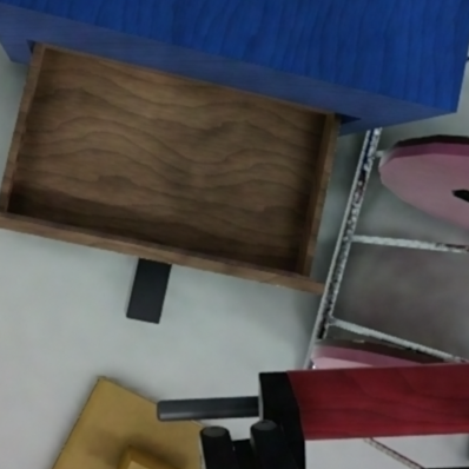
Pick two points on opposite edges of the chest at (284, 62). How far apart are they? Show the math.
Physical size ≈ 15.2 cm
Opposite edges: (19, 62), (466, 62)
Apparent size = 466 - 19 = 447 px
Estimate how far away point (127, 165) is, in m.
0.303
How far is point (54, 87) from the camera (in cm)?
30.1
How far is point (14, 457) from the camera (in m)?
0.323
